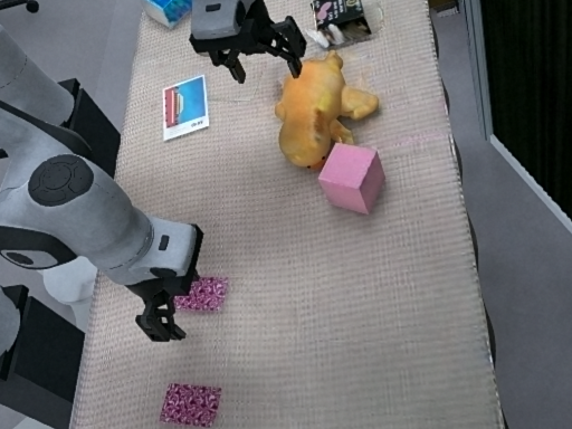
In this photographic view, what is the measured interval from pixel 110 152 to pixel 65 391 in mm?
552

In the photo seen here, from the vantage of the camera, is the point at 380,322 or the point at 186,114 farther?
the point at 186,114

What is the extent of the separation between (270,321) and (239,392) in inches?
4.46

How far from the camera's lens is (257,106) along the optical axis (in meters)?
1.23

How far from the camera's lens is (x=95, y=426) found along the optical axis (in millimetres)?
975

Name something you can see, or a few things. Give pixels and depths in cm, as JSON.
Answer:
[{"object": "pink patterned cards", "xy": [183, 412], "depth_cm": 94.0}, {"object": "yellow plush toy", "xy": [316, 84], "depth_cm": 107.7}, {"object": "black package", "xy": [339, 21], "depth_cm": 121.0}, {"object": "pink cube", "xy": [339, 180], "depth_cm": 98.4}]

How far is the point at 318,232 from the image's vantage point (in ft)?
3.39

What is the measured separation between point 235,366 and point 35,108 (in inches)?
27.66

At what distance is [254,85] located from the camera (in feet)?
4.13

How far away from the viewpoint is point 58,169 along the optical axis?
2.336 feet

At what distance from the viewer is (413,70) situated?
115.1 cm

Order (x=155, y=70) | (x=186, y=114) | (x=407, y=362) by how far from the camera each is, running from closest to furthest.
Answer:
(x=407, y=362) → (x=186, y=114) → (x=155, y=70)

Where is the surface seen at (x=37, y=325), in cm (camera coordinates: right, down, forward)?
(-44.0, 19.7, 115.5)

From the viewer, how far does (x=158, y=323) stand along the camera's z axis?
87.2 cm

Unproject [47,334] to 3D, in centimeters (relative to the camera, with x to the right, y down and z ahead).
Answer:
(-43.1, 21.7, 117.8)

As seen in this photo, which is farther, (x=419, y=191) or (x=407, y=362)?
(x=419, y=191)

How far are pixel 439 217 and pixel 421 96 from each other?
0.24 meters

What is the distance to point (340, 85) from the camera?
1.10 metres
